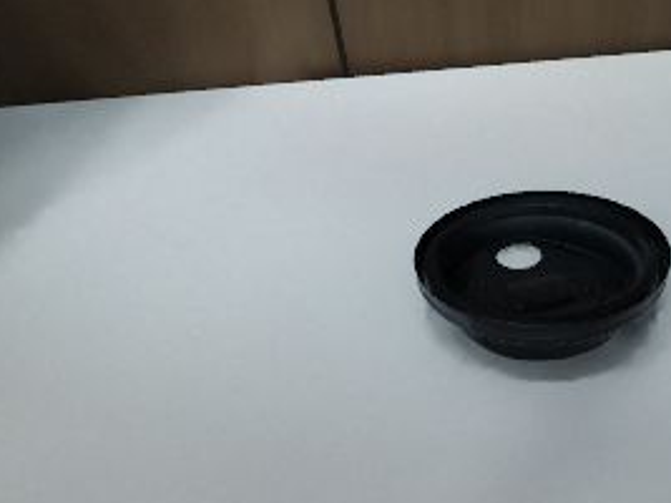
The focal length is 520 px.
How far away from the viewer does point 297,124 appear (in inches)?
14.63

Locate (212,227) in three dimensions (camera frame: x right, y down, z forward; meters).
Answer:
(-0.056, -0.009, 0.284)

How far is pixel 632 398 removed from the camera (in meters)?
0.145

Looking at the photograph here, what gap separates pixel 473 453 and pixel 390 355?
5.0 cm

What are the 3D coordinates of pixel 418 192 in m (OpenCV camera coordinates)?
(0.048, -0.028, 0.272)

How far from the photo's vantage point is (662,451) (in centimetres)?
12.9

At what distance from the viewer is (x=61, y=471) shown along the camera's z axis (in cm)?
17.8

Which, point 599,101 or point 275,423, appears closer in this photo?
point 275,423

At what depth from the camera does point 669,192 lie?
0.226m

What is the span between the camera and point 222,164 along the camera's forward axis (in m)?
0.343

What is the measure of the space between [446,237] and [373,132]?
0.505 ft

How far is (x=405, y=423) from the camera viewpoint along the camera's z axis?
159 mm

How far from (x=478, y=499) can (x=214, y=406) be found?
9.7 centimetres

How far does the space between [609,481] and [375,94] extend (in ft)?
1.044

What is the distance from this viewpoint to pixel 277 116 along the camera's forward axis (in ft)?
1.275
